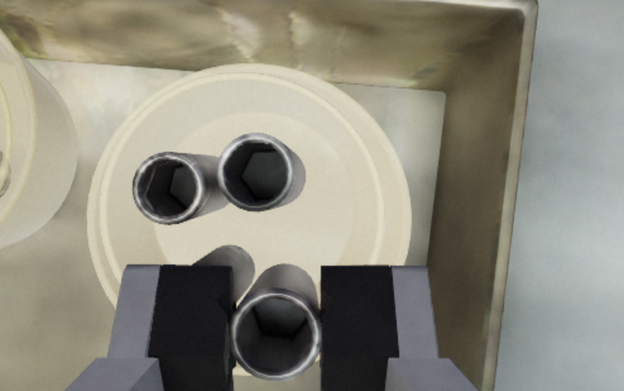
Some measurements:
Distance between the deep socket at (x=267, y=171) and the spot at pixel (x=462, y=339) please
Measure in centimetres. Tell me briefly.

6.4cm or so.

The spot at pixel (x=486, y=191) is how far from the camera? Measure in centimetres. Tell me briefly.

Close to 22.6cm.

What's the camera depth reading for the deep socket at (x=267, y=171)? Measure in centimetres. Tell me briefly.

23.0cm, roughly.

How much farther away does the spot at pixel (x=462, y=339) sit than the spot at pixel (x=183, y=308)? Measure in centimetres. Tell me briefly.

Approximately 11.0cm.

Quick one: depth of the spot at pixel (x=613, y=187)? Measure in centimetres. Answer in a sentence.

It's about 26.6cm away.

